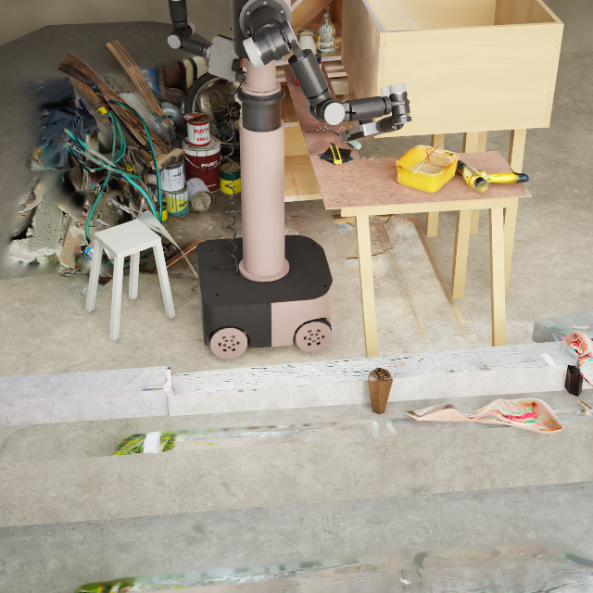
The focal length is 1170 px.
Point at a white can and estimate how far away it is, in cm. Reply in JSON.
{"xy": [207, 199], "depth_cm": 528.1}
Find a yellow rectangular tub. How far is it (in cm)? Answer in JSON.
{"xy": [429, 173], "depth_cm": 388.5}
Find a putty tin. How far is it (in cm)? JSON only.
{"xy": [201, 132], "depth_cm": 531.0}
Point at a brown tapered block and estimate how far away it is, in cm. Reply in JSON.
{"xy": [375, 385], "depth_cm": 340.4}
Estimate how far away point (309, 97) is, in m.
3.65
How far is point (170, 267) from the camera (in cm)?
488.7
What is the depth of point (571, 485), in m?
3.54
